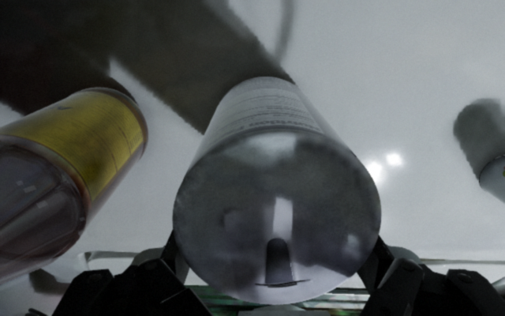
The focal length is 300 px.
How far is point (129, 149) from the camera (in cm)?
20.8
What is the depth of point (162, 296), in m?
0.101
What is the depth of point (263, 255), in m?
0.129
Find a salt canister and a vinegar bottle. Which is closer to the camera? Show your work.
Salt canister: at (248, 189), depth ≈ 11.6 cm
Vinegar bottle: at (72, 171), depth ≈ 14.6 cm
Compare the depths: 11.6 < 14.6
Answer: salt canister
